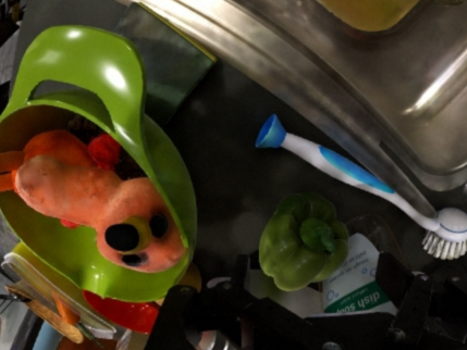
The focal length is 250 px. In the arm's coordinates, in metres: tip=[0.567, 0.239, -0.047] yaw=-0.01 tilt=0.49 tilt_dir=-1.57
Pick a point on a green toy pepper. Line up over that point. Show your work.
Green toy pepper: at (292, 240)
Going straight down, the gripper lands at: (307, 225)
Error right in the picture: about -0.013 m
Error up in the picture: about -0.001 m
Picture right, in the arm's axes = (cos(yaw), sin(yaw)) = (cos(-0.01), sin(-0.01)) = (1.000, -0.010)
Picture up, in the arm's axes = (-sin(yaw), cos(yaw)) = (0.010, 1.000)
Move = error right * picture right + error up * picture up = -0.013 * (1.000, -0.010) + (-0.001) * (0.010, 1.000) = (-0.013, -0.001) m
New position = tip + move = (0.567, 0.239) + (-0.013, -0.001) = (0.554, 0.238) m
Distance to move = sqrt((-0.013)^2 + (-0.001)^2) = 0.013 m
Lined up to begin with (within 0.02 m)? 0.013 < 0.02, so yes
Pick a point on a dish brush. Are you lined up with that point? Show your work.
Dish brush: at (445, 229)
Going straight down, the gripper lands at: (307, 225)
Error right in the picture: about 0.155 m
Error up in the picture: about -0.019 m
Picture right, in the arm's axes = (cos(yaw), sin(yaw)) = (cos(-0.01), sin(-0.01)) = (1.000, -0.010)
Picture up, in the arm's axes = (-sin(yaw), cos(yaw)) = (0.010, 1.000)
Move = error right * picture right + error up * picture up = 0.155 * (1.000, -0.010) + (-0.019) * (0.010, 1.000) = (0.155, -0.021) m
New position = tip + move = (0.567, 0.239) + (0.155, -0.021) = (0.722, 0.218) m
Distance to move = sqrt(0.155^2 + (-0.021)^2) = 0.156 m
Lined up (within 0.02 m)? 0.156 >= 0.02, so no
